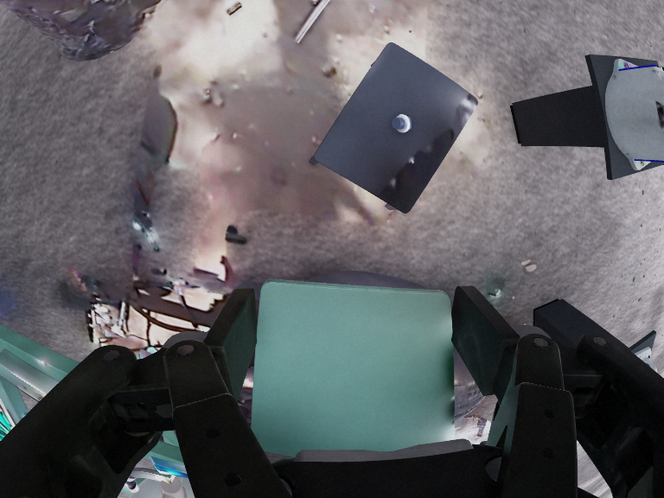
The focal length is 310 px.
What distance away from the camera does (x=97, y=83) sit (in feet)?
1.980

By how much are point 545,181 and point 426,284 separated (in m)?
0.447

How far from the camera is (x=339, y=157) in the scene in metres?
0.504

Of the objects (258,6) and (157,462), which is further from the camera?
(258,6)

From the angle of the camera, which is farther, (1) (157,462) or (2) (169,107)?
(2) (169,107)

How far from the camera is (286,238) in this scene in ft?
2.442

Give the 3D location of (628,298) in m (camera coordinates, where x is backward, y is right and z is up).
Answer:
(-0.832, 1.174, -0.197)

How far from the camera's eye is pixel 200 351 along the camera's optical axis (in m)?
0.064

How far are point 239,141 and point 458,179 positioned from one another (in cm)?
53.1

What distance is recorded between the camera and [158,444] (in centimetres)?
42.9

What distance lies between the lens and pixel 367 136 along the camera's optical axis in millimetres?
493

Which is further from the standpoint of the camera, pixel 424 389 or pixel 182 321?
pixel 182 321

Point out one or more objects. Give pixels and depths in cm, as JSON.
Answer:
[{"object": "stool", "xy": [394, 73], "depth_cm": 46.0}]

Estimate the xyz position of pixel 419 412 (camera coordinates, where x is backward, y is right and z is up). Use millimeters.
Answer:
(-122, 39, -72)

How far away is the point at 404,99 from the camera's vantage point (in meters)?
0.473

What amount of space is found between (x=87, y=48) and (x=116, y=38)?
9.0 cm

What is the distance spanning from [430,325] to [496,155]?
75.0 cm

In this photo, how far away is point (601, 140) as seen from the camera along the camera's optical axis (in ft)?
1.284
